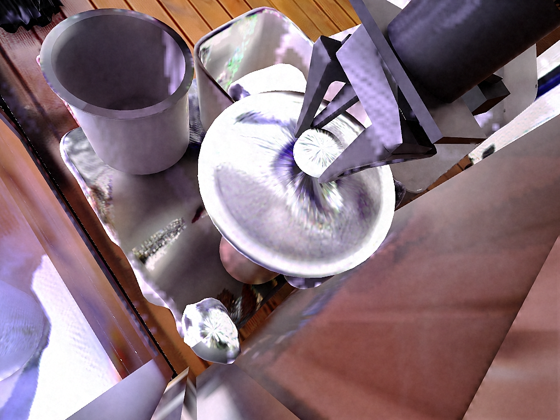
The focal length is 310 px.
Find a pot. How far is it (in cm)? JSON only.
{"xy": [108, 73], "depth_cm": 51.6}
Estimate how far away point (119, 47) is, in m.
0.485
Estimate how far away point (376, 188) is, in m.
0.289
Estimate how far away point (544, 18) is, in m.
0.129
